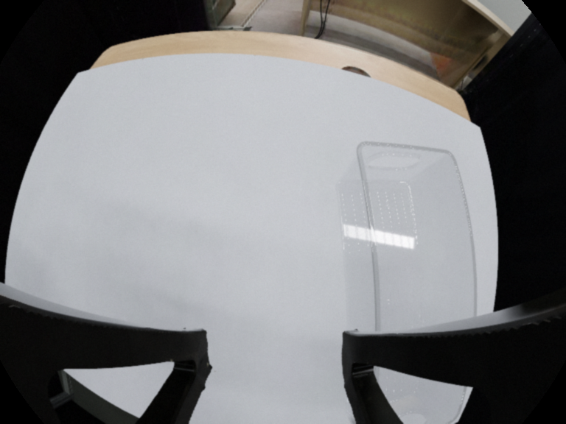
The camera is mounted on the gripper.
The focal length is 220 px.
Forward distance along the gripper's pointing direction, fingertips to the clear plastic long tray at x=394, y=272?
13.2 centimetres

Find the distance between the spot at x=228, y=44 and the camera.
28.7 centimetres

Say whether the spot at x=379, y=57 is less than 26 centimetres from the pincer tips. Answer yes or no.
no

